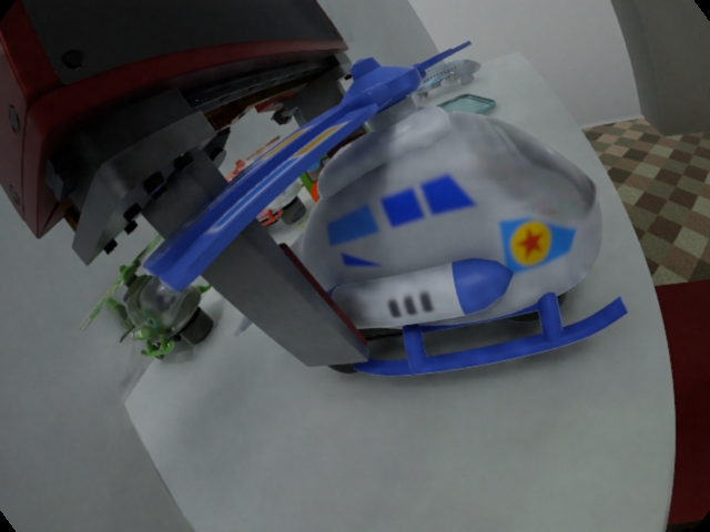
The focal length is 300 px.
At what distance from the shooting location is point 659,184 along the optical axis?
36.61 inches

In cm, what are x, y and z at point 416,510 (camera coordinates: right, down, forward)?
(2.2, 8.6, 7.8)

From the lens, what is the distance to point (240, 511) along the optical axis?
0.347ft

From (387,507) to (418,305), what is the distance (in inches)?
3.07

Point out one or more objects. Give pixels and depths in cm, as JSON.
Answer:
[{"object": "green toy helicopter", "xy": [151, 307], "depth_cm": 23.3}, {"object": "toy airplane", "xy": [460, 69], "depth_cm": 54.4}]

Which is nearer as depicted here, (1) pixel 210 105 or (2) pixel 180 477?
(1) pixel 210 105

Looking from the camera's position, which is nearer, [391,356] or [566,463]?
[566,463]

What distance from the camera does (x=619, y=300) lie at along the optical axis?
6.0 centimetres

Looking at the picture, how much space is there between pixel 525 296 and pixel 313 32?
128mm

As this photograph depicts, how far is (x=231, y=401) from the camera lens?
17.9 centimetres

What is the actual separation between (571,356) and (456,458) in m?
0.06

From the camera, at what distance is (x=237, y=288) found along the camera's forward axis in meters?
0.07

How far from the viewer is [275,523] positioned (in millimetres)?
94

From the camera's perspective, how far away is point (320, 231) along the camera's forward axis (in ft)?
0.32

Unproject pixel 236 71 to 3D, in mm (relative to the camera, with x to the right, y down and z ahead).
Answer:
(-31, -51, 62)

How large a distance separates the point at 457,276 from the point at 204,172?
0.07m

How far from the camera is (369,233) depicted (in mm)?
85
